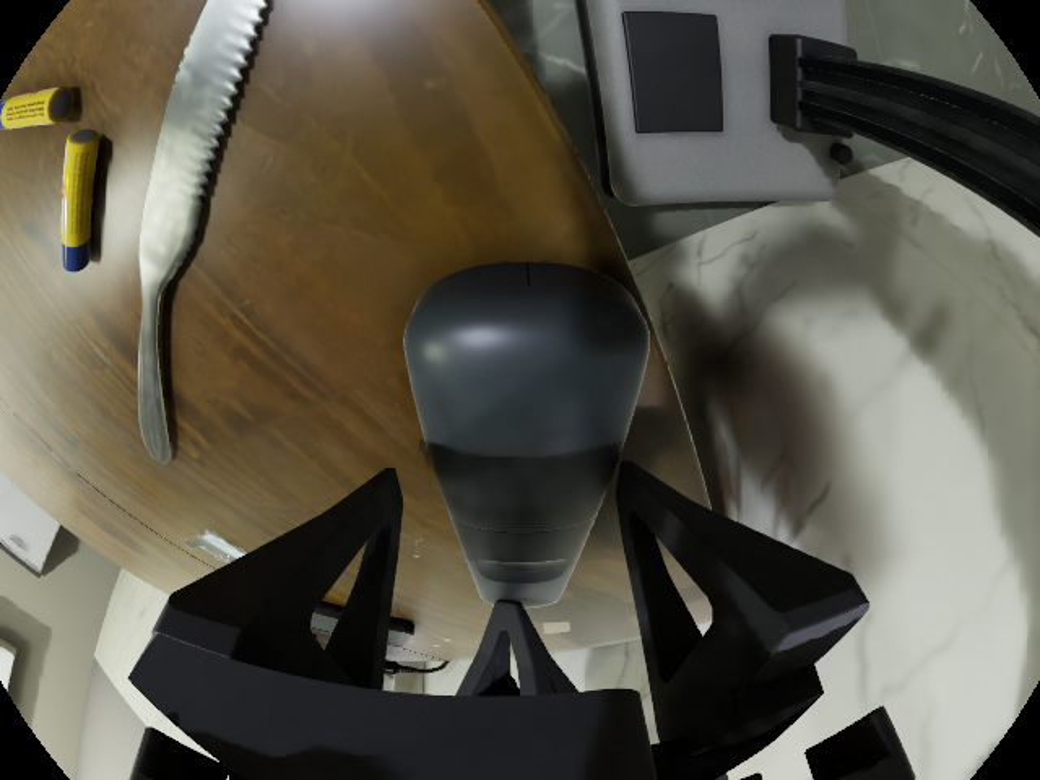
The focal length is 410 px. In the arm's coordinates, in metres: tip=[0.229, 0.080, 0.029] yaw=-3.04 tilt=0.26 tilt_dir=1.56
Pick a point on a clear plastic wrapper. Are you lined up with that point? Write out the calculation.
Clear plastic wrapper: at (225, 551)
Going straight down, the gripper lands at: (508, 471)
Gap right in the image ≈ -0.199 m
Gap up in the image ≈ -0.129 m
Image right, in the arm's axes = (cos(yaw), sin(yaw)) = (cos(-3.04), sin(-3.04)) = (-0.995, -0.101)
Image up, in the arm's axes = (-sin(yaw), cos(yaw)) = (0.101, -0.995)
Move = gap right × image right + gap up × image up = -0.199 × (-0.995, -0.101) + (-0.129) × (0.101, -0.995) = (0.185, 0.148) m
Target = tip + move = (0.229, 0.080) + (0.185, 0.148) = (0.414, 0.228) m
Distance to move = √(0.185² + 0.148²) = 0.237 m
Lined up (within 0.02 m)? 0.237 ≥ 0.02, so no
